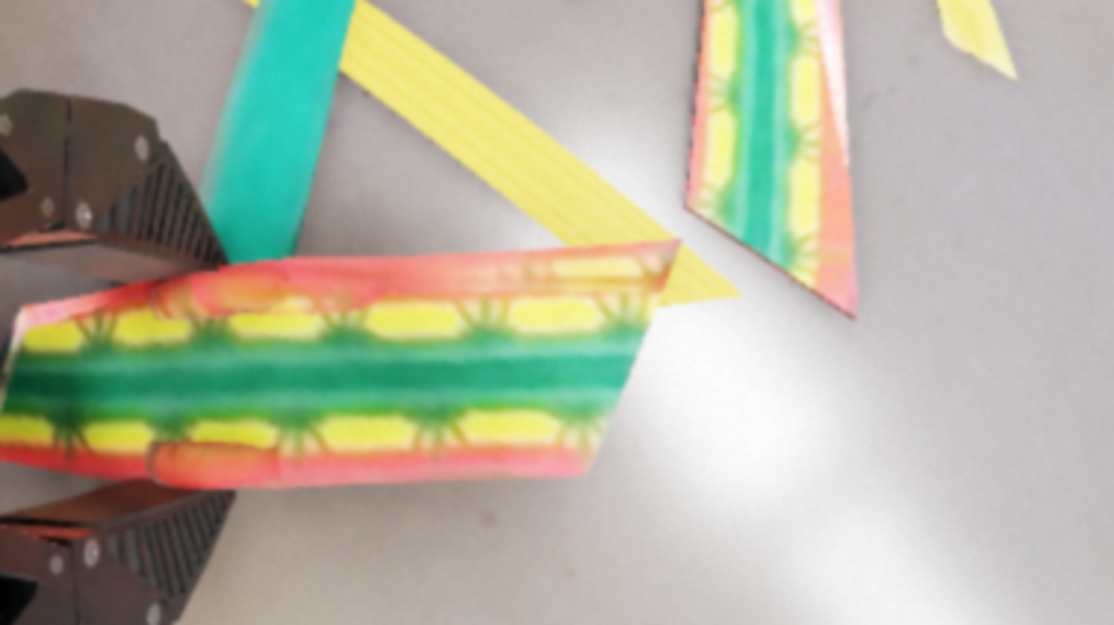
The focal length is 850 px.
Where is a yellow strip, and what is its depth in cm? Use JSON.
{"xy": [605, 213], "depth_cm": 23.2}
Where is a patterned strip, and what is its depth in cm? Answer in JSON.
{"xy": [534, 361], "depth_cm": 19.5}
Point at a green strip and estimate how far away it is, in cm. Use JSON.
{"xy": [278, 154], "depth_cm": 24.3}
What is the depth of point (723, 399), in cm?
23.0
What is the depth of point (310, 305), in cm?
19.4
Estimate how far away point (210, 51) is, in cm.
25.1
